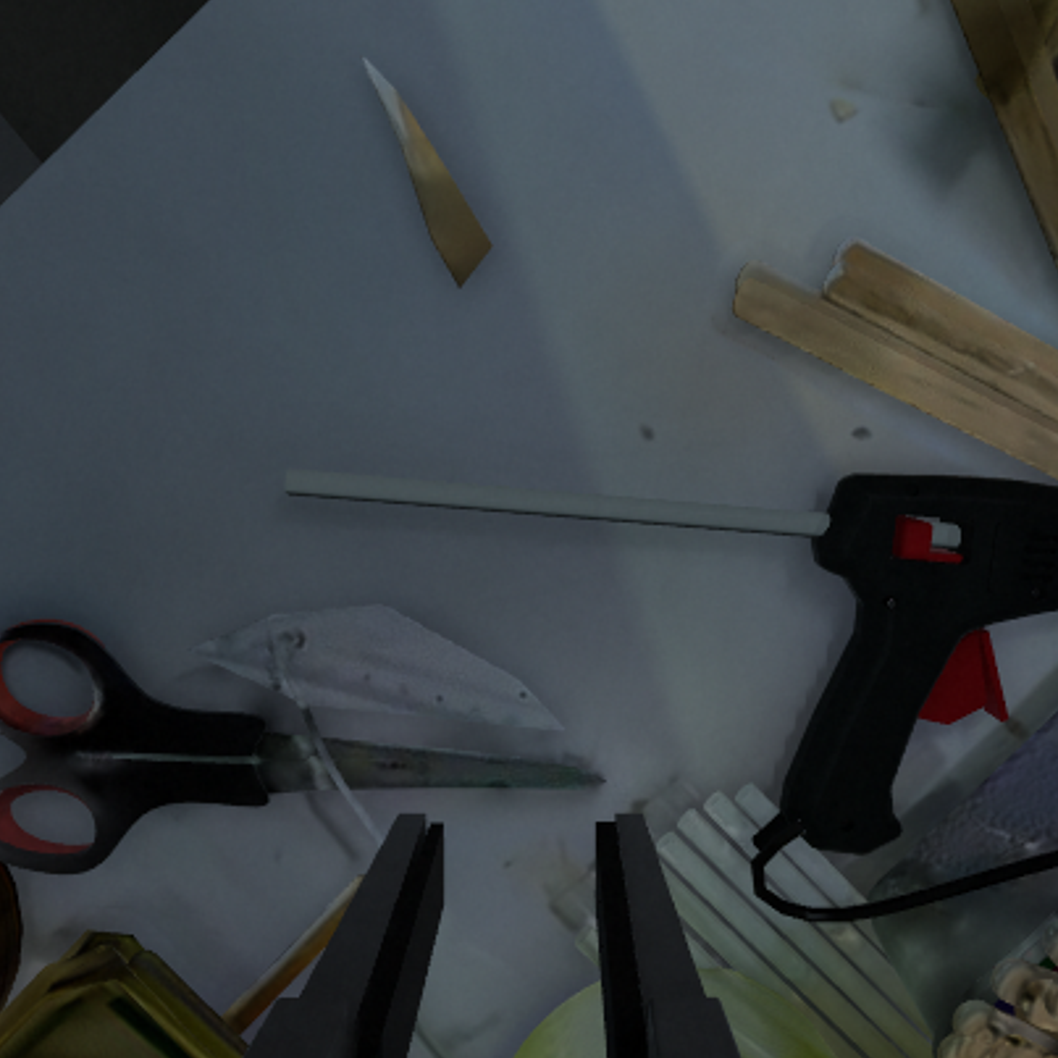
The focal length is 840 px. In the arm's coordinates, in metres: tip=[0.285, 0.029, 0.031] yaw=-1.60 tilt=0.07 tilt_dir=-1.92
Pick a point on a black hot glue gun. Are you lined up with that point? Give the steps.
Black hot glue gun: pixel (1009, 534)
Where the gripper would land: (510, 638)
Error right in the image ~ 0.133 m
Error up in the image ~ 0.032 m
Image right, in the arm's axes = (cos(yaw), sin(yaw)) = (cos(-1.60), sin(-1.60)) = (-0.029, -1.000)
Image up, in the arm's axes = (-sin(yaw), cos(yaw)) = (1.000, -0.029)
Move = error right * image right + error up * image up = 0.133 * (-0.029, -1.000) + 0.032 * (1.000, -0.029) = (0.028, -0.134) m
New position = tip + move = (0.285, 0.029) + (0.028, -0.134) = (0.313, -0.105) m
Length of the move = sqrt(0.028**2 + (-0.134)**2) = 0.137 m
Lined up (within 0.02 m)? 0.137 >= 0.02, so no
